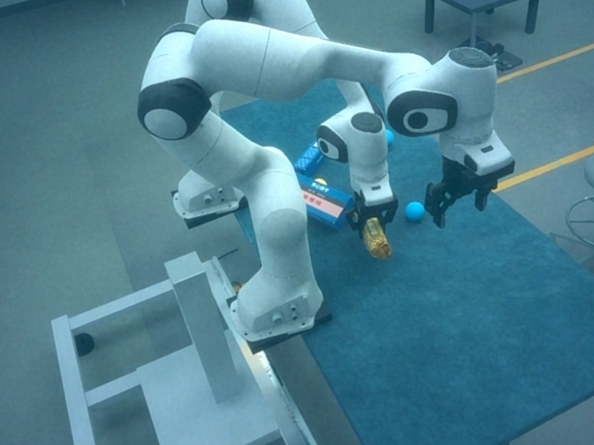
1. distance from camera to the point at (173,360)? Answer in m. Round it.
2.1 metres
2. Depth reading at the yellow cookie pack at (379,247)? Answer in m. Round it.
1.5 metres
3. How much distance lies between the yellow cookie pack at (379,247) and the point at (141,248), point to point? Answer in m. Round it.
1.6 metres
